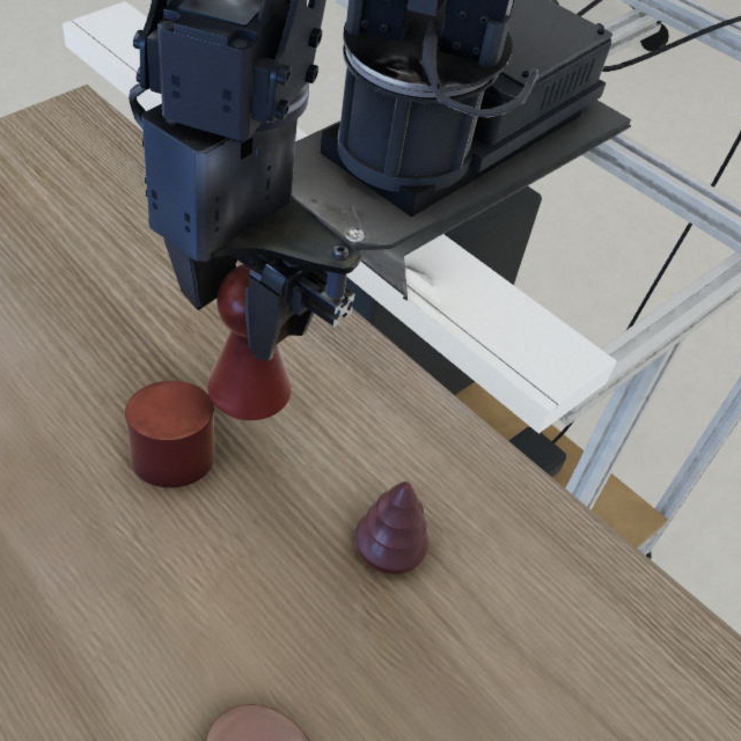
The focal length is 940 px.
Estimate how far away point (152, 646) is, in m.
0.410
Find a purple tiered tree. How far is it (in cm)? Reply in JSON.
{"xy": [395, 530], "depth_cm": 41.8}
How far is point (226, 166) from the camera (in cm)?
29.8
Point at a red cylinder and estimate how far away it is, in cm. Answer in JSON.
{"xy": [183, 452], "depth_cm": 44.2}
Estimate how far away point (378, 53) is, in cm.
55.3
